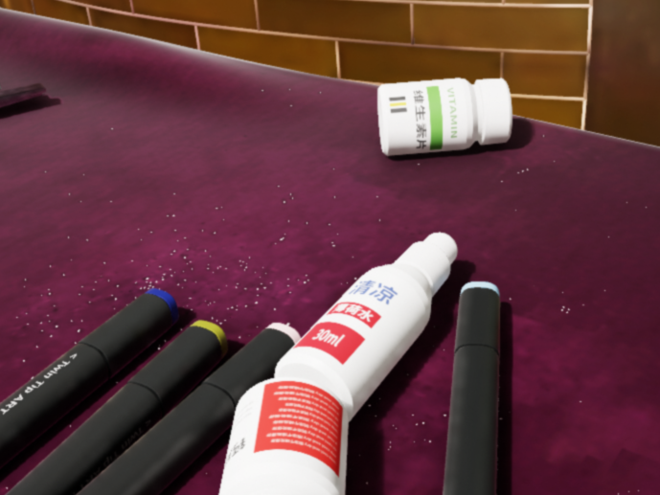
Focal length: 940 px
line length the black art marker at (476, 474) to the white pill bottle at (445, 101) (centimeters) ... 22.1
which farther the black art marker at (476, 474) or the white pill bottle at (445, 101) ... white pill bottle
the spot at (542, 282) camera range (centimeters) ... 35.5
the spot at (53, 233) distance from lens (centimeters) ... 41.5
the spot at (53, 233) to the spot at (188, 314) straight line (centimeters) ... 9.6
